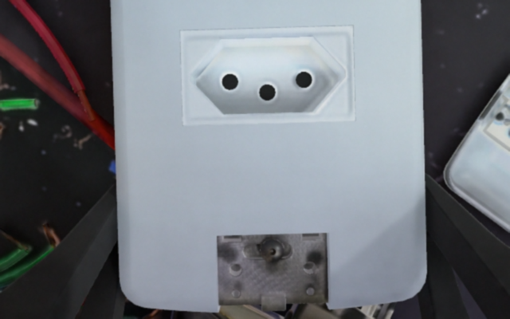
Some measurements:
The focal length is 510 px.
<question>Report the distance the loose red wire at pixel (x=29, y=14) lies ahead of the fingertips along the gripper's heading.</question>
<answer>0.061 metres</answer>
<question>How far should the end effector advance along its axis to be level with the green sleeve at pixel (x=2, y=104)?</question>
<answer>0.046 metres</answer>
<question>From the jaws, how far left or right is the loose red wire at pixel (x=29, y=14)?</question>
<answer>0.080 metres left</answer>
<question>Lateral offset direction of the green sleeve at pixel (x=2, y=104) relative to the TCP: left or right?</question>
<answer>Left</answer>
